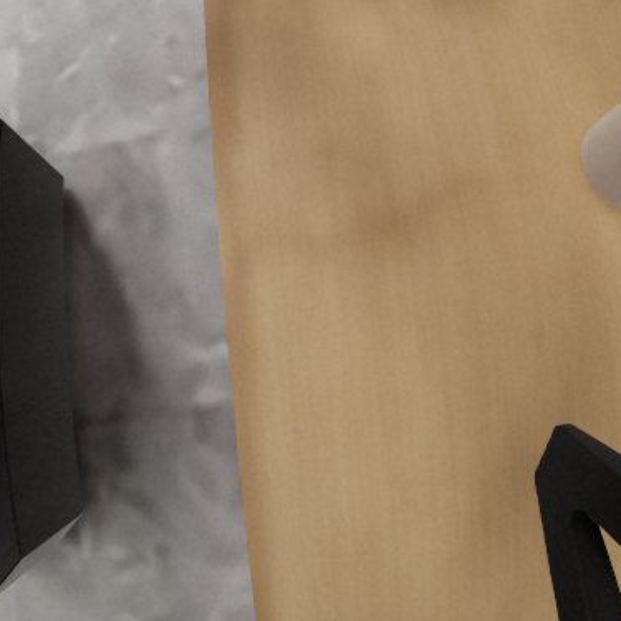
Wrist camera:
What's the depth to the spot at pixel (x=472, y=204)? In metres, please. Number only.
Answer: 0.343
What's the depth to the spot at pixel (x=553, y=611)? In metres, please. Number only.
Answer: 0.321
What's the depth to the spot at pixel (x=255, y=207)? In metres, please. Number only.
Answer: 0.334
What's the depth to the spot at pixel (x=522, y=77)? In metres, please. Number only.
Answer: 0.356
